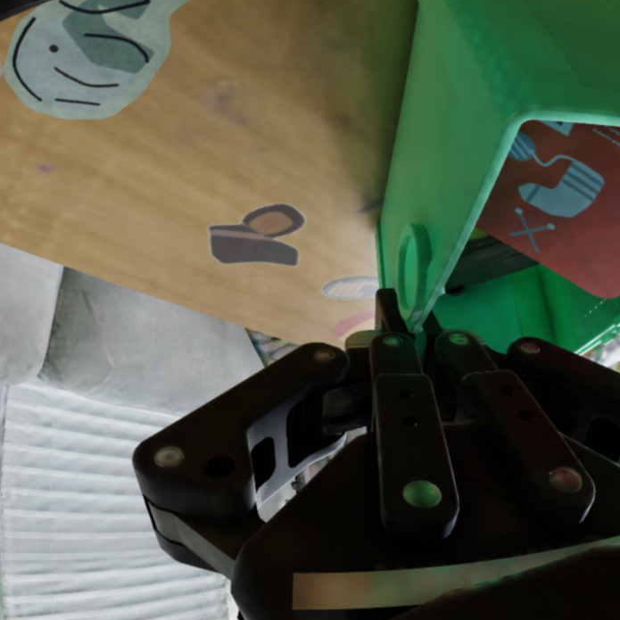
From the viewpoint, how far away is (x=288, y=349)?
1316mm

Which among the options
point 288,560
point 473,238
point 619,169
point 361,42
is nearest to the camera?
point 288,560

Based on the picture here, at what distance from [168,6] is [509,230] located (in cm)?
10.8

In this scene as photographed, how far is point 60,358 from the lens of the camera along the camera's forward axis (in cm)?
97.6

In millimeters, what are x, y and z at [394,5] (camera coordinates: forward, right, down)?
(99, 21, -73)

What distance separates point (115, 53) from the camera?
0.104 meters

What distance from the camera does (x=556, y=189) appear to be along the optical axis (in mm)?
105

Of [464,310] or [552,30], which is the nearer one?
[552,30]

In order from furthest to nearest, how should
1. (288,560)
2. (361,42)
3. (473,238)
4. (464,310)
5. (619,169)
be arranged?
(464,310) → (473,238) → (361,42) → (619,169) → (288,560)

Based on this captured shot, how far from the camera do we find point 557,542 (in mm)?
63

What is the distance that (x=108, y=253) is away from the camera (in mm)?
196

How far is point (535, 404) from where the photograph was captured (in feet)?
0.286

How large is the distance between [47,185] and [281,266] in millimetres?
109

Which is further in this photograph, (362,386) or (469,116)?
(362,386)

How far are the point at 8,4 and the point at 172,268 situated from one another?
0.175 meters

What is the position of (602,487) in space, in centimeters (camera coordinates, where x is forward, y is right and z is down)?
(7.3, 5.4, 3.3)

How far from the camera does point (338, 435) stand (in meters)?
0.122

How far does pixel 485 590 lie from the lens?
0.122 feet

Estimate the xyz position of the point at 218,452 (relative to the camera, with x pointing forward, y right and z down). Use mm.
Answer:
(84, -17, 26)

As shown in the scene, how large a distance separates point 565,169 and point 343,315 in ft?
0.623

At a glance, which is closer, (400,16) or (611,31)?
(611,31)

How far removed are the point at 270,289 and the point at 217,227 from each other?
0.203 feet

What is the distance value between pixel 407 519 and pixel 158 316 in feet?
4.034
